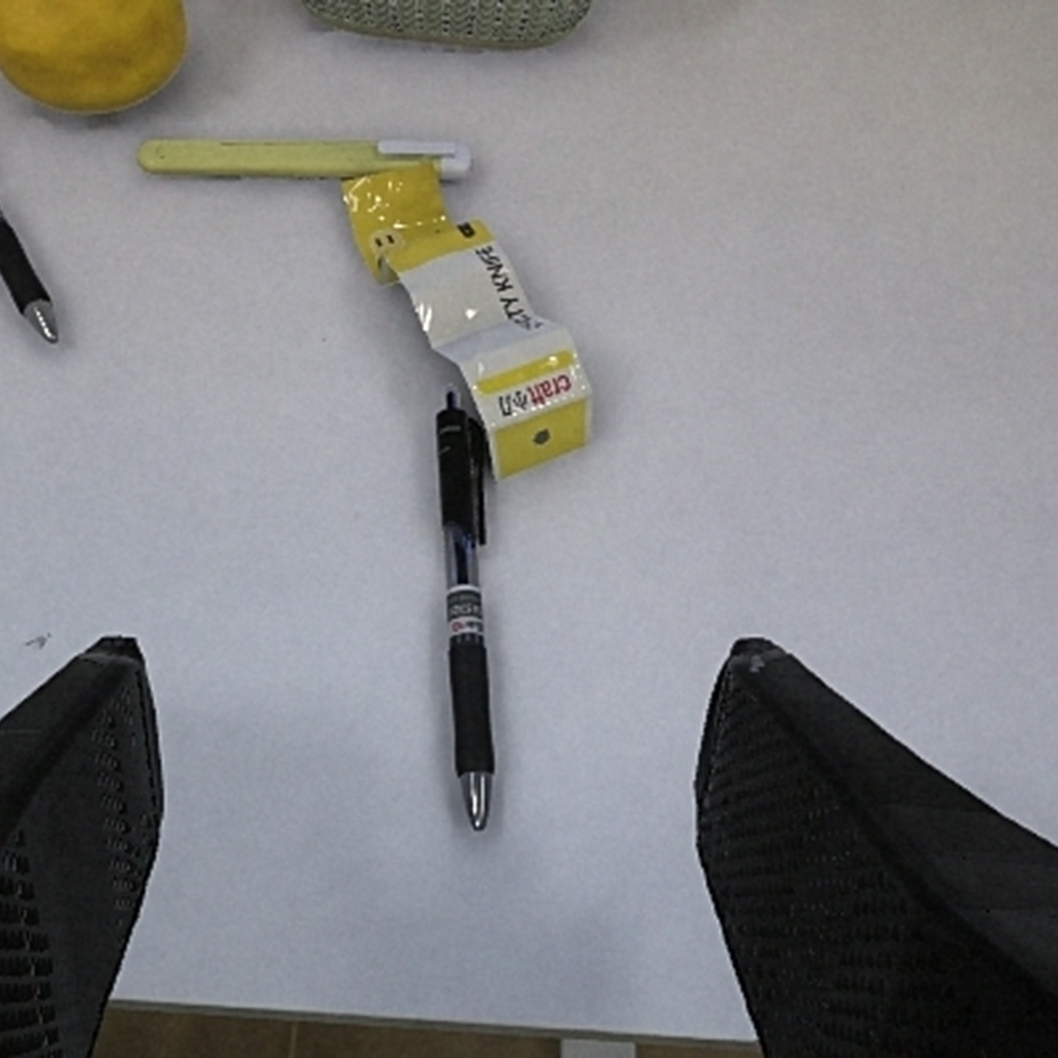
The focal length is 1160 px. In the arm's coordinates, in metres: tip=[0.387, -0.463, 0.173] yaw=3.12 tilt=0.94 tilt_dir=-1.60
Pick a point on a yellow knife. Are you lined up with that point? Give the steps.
Yellow knife: at (215, 160)
Where the gripper would land if lowered vertically: (410, 985)
Gap right in the image ~ -0.079 m
Gap up in the image ~ 0.288 m
Image right, in the arm's axes = (cos(yaw), sin(yaw)) = (cos(3.12), sin(3.12)) = (-1.000, 0.022)
Image up, in the arm's axes = (-sin(yaw), cos(yaw)) = (-0.022, -1.000)
Move = gap right * image right + gap up * image up = -0.079 * (-1.000, 0.022) + 0.288 * (-0.022, -1.000) = (0.073, -0.290) m
Target = tip + move = (0.387, -0.463) + (0.073, -0.290) = (0.460, -0.753) m
Distance to move = sqrt(0.073**2 + (-0.290)**2) = 0.299 m
Lined up (within 0.02 m)? 0.299 >= 0.02, so no
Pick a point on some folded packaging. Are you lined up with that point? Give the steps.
Folded packaging: at (456, 297)
Where the gripper would land if lowered vertically: (410, 985)
Gap right in the image ~ 0.010 m
Gap up in the image ~ 0.213 m
Image right, in the arm's axes = (cos(yaw), sin(yaw)) = (cos(3.12), sin(3.12)) = (-1.000, 0.022)
Image up, in the arm's axes = (-sin(yaw), cos(yaw)) = (-0.022, -1.000)
Move = gap right * image right + gap up * image up = 0.010 * (-1.000, 0.022) + 0.213 * (-0.022, -1.000) = (-0.015, -0.213) m
Target = tip + move = (0.387, -0.463) + (-0.015, -0.213) = (0.372, -0.676) m
Distance to move = sqrt((-0.015)**2 + (-0.213)**2) = 0.214 m
Lined up (within 0.02 m)? 0.214 >= 0.02, so no
